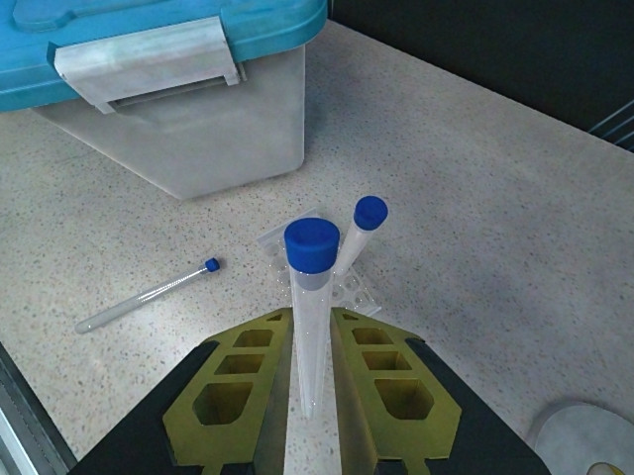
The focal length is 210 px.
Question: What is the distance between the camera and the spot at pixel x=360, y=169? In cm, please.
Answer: 30.6 cm.

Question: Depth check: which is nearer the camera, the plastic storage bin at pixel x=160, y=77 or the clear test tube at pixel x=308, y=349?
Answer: The clear test tube.

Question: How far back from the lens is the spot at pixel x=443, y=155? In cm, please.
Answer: 31.2 cm.

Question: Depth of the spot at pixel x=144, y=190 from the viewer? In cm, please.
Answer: 30.0 cm.

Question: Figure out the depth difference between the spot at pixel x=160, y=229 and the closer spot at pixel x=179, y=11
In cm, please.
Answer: 14.2 cm.

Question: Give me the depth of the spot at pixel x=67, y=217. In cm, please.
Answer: 28.8 cm.

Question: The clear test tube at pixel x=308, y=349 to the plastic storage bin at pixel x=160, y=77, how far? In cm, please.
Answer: 17.8 cm.

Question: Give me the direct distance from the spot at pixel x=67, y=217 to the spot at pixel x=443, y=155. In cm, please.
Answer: 53.9 cm.

